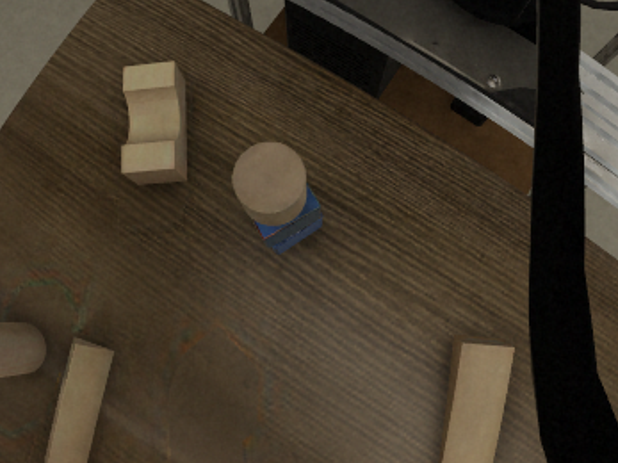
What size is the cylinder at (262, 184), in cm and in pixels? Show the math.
Real size: about 2.9 cm
Edges: (233, 184), (306, 184)
Size in the image = 306 - 233 = 73 px
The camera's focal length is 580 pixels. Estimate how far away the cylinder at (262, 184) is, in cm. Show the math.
Distance from the camera = focal length * real size / size in the image = 580 * 2.9 / 73 = 23.0 cm
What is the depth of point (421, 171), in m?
0.32
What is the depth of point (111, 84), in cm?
32.5
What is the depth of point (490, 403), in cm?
28.9
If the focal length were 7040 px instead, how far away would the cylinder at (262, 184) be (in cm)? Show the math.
Distance from the camera = focal length * real size / size in the image = 7040 * 2.9 / 73 = 279.7 cm
